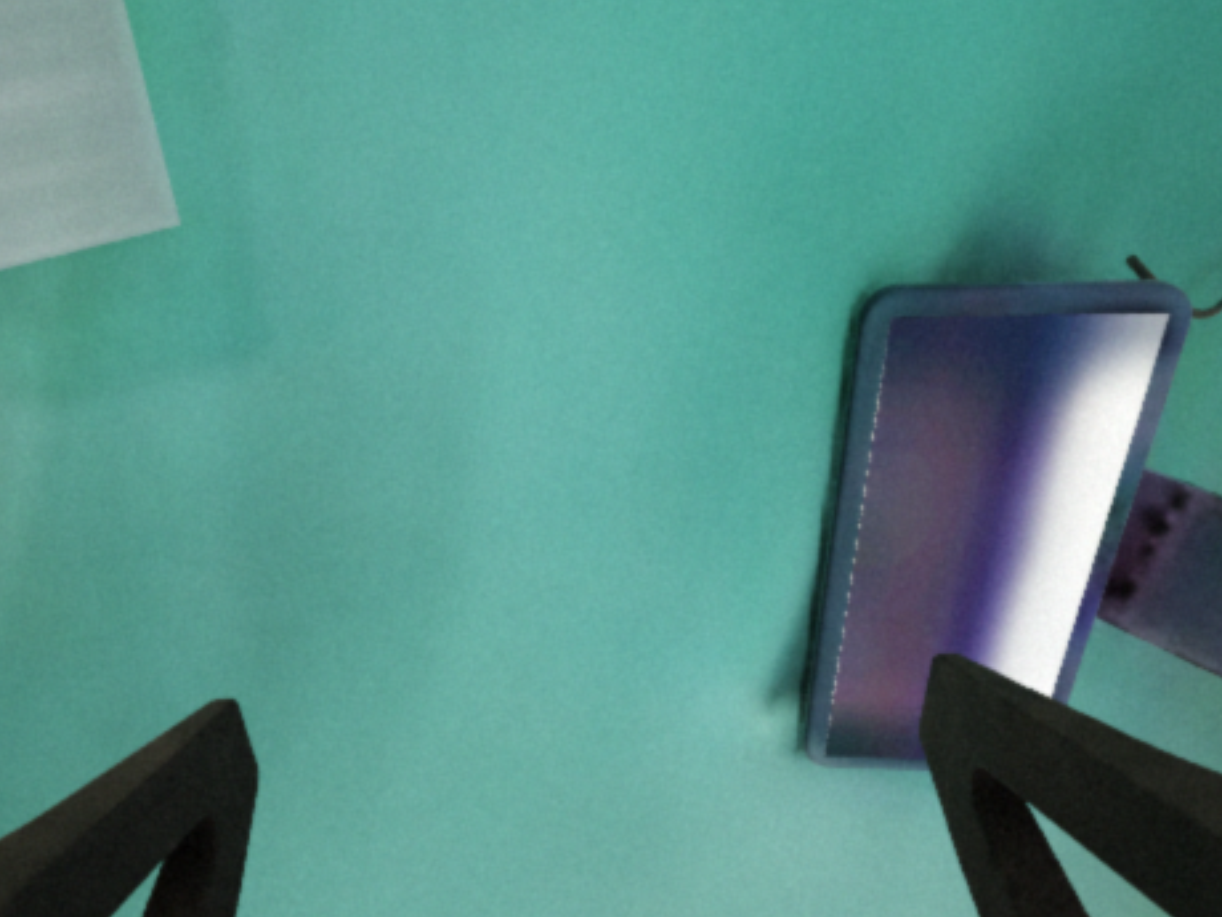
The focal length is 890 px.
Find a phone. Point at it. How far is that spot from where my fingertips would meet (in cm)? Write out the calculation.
Where the fingertips would meet: pixel (586, 713), depth ≈ 11.8 cm
Phone: pixel (989, 394), depth ≈ 23.9 cm
Forward = object depth − fingertip depth = 23.9 − 11.8 = 12.1 cm
Right of the fingertips ≈ 11.2 cm
Down from the fingertips ≈ -6.1 cm
Straight-line distance = √(forward² + right² + down²) = √(12.1² + 11.2² + (-6.1)²) = 17.6 cm
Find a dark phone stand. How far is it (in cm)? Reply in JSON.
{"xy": [1175, 562], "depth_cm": 25.9}
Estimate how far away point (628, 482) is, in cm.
22.9
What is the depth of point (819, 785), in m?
0.337
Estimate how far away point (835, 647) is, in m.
0.286
